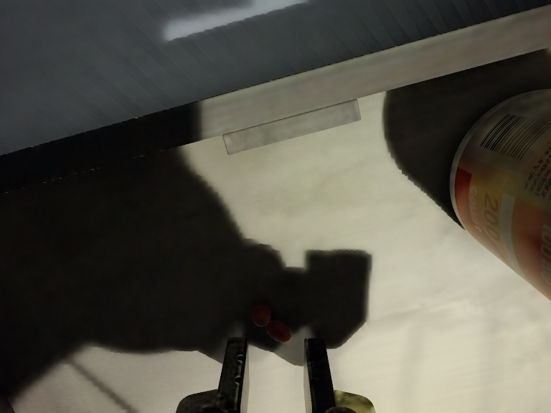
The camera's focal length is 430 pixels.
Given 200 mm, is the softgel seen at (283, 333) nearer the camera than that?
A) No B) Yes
B) Yes
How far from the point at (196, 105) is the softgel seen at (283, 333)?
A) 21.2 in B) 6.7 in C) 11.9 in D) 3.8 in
D) 3.8 in
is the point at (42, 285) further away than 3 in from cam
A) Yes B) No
A) Yes
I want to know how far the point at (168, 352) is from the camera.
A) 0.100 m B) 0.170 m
B) 0.170 m
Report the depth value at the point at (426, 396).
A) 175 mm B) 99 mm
A) 175 mm
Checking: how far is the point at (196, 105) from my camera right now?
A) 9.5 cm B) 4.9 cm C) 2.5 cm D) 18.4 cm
A) 9.5 cm
